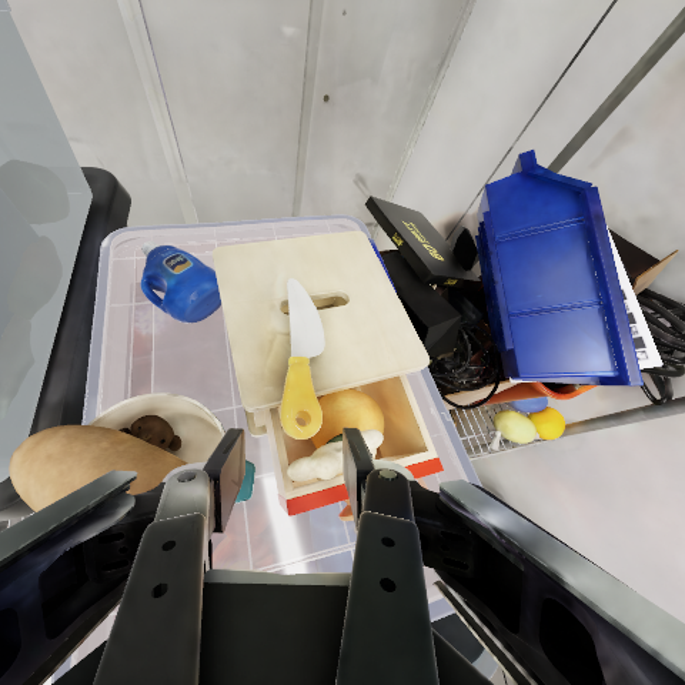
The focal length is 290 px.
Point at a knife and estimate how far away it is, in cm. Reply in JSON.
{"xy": [294, 394], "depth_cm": 18.4}
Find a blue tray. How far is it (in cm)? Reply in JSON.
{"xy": [524, 256], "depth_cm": 44.1}
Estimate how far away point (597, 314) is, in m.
0.400
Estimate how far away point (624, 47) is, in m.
0.533
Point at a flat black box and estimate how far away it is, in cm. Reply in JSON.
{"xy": [403, 220], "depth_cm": 60.0}
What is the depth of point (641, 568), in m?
0.626
